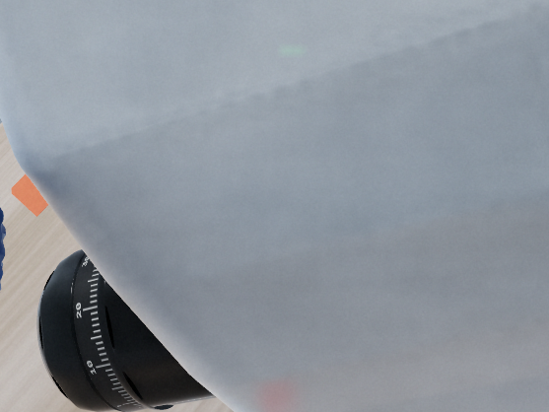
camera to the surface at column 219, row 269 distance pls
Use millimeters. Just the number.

103

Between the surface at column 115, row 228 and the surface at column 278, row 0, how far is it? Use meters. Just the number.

0.037

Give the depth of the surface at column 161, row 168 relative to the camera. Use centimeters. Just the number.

9.2

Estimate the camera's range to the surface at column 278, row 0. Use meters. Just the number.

0.081

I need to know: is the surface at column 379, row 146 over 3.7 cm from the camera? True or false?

True

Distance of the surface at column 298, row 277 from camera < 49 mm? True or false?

False

